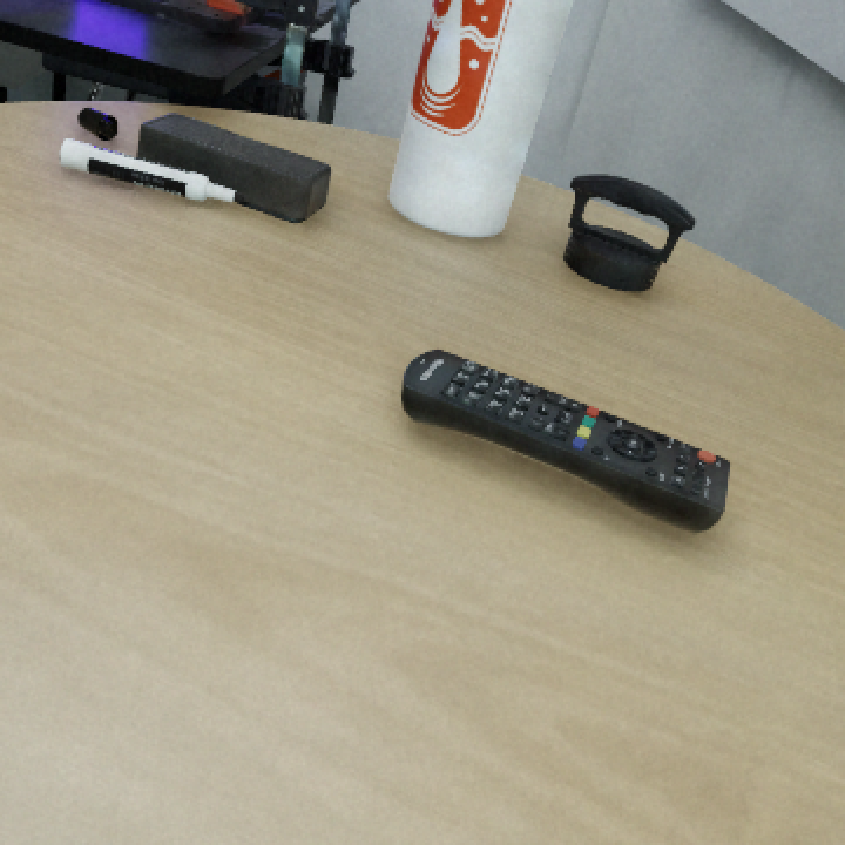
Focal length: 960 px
Out of the black remote control and the black flask lid, the one further from the camera is the black flask lid.
At its longest, the black remote control measures roughly 15.7 cm.
The real width of the black flask lid is roughly 7.6 cm.
